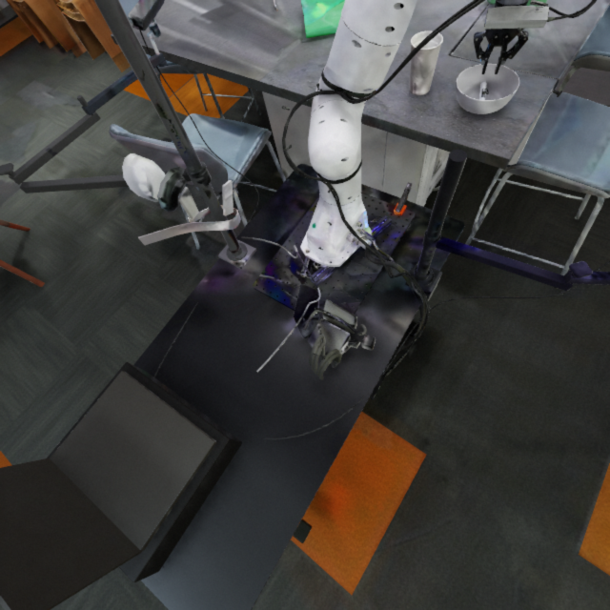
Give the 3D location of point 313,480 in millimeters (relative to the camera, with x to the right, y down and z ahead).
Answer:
(18, 398, 790)

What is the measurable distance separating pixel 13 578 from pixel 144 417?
0.32 meters

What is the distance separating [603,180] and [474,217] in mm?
747

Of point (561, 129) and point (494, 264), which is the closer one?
point (494, 264)

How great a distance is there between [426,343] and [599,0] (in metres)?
1.43

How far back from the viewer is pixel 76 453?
78.3 centimetres

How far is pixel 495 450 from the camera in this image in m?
1.51

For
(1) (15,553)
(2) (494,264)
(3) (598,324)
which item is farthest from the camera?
(3) (598,324)

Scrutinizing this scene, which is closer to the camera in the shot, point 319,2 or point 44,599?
point 44,599

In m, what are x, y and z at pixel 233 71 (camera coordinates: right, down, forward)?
(-0.278, -0.901, 1.348)

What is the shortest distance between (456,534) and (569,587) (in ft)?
1.33

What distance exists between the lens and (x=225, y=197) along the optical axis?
33.98 inches

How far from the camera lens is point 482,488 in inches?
57.52

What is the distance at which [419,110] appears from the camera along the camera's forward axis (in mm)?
1105

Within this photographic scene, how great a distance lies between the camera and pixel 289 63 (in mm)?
1319

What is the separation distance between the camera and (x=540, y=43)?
1161 millimetres

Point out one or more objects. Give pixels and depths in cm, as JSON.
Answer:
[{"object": "chair", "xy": [551, 154], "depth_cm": 140.9}]

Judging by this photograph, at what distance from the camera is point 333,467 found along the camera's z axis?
5.174 feet
